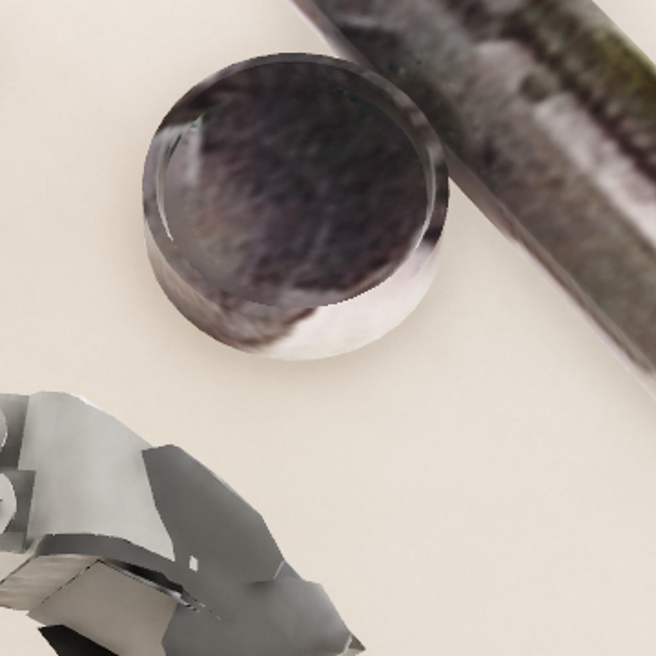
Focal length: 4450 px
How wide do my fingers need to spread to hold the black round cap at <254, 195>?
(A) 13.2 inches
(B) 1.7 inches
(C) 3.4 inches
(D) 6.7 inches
B

